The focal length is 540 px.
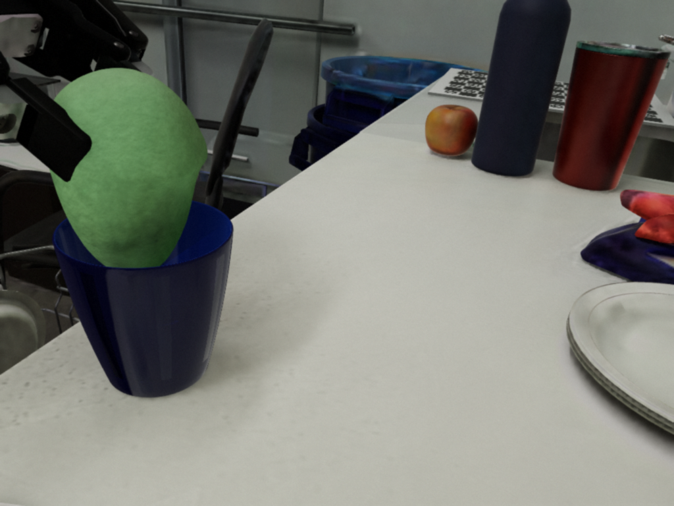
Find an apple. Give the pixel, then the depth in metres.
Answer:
(458, 128), 0.642 metres

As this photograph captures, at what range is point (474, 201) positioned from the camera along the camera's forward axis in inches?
21.22

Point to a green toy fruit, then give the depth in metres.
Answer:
(162, 152), 0.210 metres

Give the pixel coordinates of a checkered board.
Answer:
(459,79)

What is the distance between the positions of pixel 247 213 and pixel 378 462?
0.28m

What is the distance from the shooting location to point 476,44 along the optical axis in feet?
6.20

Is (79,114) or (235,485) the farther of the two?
(235,485)

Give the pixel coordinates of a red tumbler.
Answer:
(601, 151)

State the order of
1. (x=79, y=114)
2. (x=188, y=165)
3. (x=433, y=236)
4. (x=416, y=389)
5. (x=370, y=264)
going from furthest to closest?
1. (x=433, y=236)
2. (x=370, y=264)
3. (x=416, y=389)
4. (x=188, y=165)
5. (x=79, y=114)

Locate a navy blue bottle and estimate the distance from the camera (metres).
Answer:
(545, 28), 0.546 metres

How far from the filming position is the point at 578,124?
57.7 cm

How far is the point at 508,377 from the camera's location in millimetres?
297

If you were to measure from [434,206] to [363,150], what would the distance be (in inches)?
7.17

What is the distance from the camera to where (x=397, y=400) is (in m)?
0.27

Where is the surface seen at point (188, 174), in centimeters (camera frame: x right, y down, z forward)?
(-6.1, -3.2, 22.2)

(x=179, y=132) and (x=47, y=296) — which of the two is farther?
(x=47, y=296)

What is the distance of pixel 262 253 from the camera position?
1.327 feet

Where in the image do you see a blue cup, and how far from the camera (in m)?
(165, 318), 0.231 m

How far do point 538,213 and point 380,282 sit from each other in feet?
0.74

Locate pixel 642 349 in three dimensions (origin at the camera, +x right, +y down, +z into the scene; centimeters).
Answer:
(18.0, 5.7, 31.9)

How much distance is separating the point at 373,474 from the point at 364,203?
0.31 m

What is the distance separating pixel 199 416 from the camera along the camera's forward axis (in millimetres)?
254

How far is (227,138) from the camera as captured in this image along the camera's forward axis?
116.6 cm
